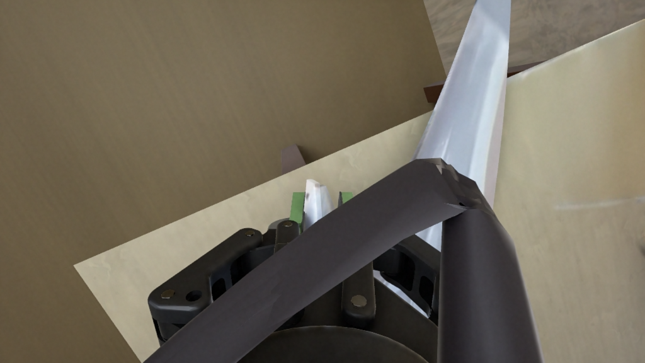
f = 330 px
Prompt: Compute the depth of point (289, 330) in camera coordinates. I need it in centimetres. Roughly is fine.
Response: 8 centimetres

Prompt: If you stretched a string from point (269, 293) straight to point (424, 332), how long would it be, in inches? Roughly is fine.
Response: 3 inches

